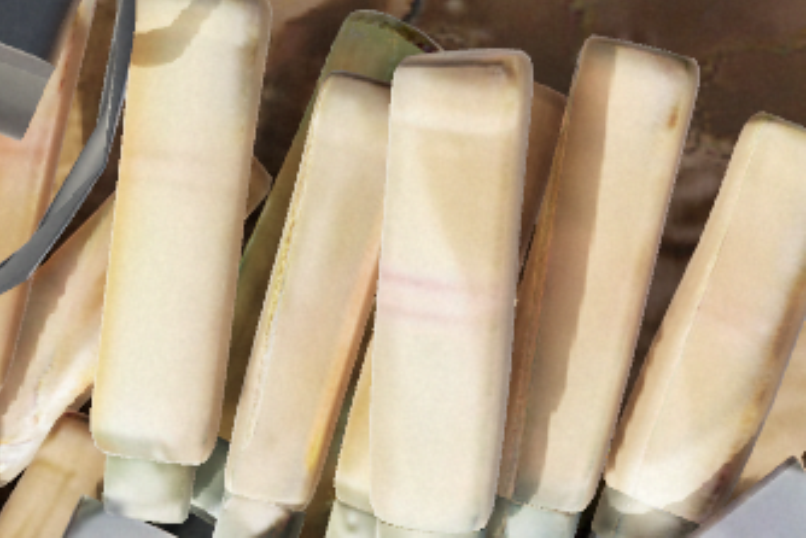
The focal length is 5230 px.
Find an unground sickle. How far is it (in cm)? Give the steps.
Pixel: (428, 372)
Edges: (379, 288), (516, 298)
Size in the image = sqrt((516 - 379)**2 + (298 - 288)**2) = 137 px
Physical size ~ 2.9 cm
Depth = focal length * physical size / size in the image = 5230 * 2.9 / 137 = 110.7 cm
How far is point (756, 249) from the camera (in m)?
1.146
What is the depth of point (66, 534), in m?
1.149
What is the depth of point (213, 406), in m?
1.144
